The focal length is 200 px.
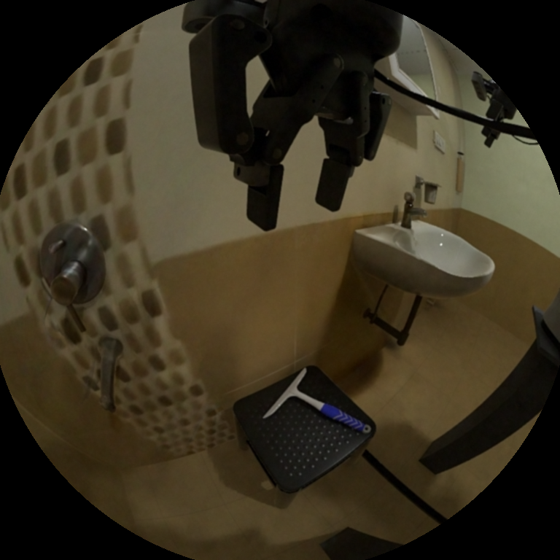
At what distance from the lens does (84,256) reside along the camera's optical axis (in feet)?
0.717

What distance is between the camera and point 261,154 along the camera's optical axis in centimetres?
7.4

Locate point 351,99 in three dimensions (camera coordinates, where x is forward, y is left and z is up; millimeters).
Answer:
(76, -40, 101)

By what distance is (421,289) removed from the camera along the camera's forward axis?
41.5cm

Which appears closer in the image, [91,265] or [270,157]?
[270,157]

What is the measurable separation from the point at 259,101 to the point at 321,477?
832 mm

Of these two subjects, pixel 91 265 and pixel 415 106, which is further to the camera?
pixel 415 106

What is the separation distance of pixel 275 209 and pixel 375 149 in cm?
10.0

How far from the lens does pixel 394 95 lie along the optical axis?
368 mm

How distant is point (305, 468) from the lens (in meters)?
0.299

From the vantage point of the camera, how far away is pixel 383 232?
52.5 cm

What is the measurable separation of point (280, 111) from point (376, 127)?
0.294 ft

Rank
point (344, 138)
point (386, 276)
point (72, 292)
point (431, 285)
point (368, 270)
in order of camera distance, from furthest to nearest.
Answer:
point (368, 270)
point (386, 276)
point (431, 285)
point (72, 292)
point (344, 138)

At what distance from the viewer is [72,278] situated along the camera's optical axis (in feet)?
0.596

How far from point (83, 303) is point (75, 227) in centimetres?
14.0

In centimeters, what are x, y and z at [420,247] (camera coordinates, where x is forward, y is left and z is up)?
(60.3, -50.9, 11.8)

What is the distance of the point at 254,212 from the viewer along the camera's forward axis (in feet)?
0.356
